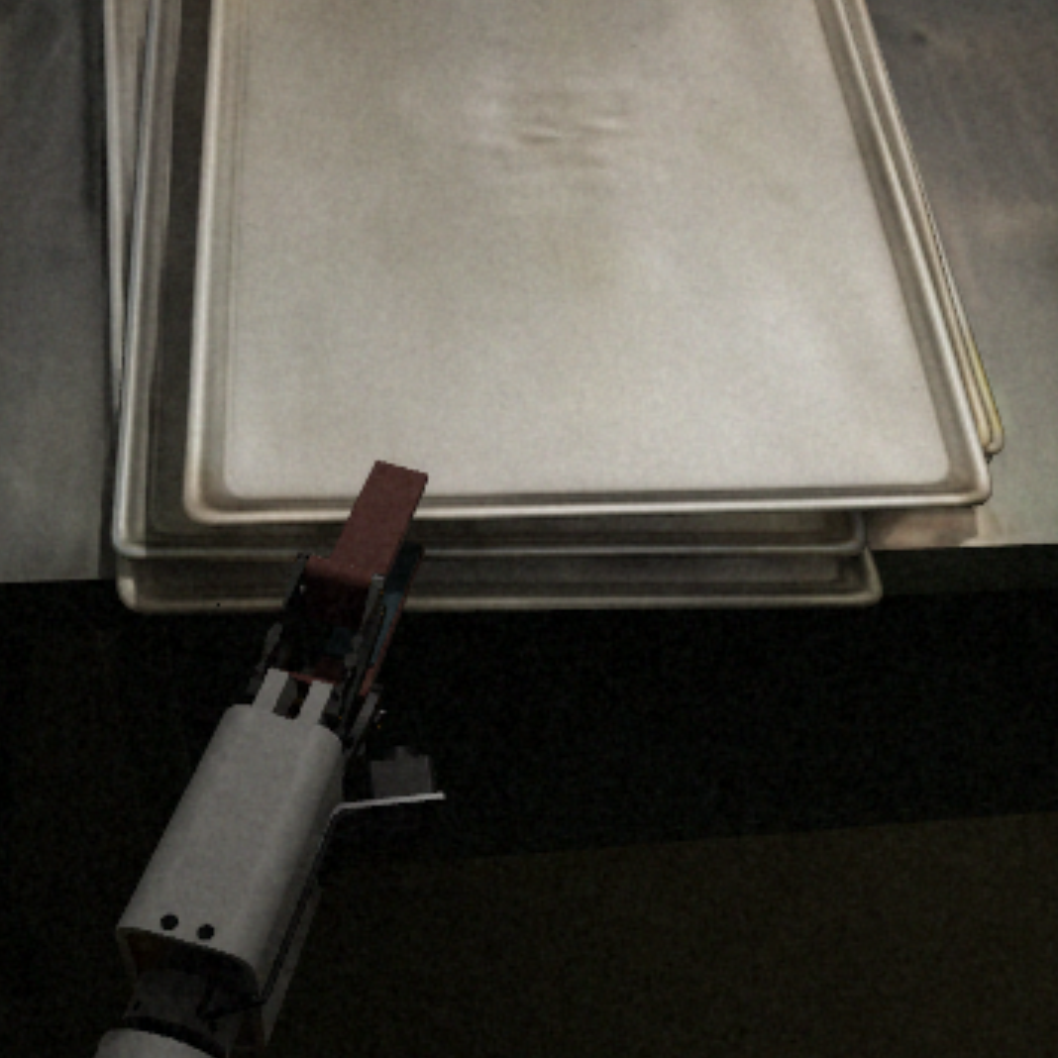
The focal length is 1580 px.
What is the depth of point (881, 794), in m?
1.375
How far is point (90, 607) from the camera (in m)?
0.662
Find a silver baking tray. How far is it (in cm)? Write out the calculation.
Position in the image: (604, 173)
Edges: (199, 182), (902, 182)
Span in the image = 902 - 199 = 703 px
Real span: about 33.3 cm
Depth = focal length * real span / span in the image = 1580 * 33.3 / 703 = 74.8 cm
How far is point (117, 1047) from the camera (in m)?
0.469
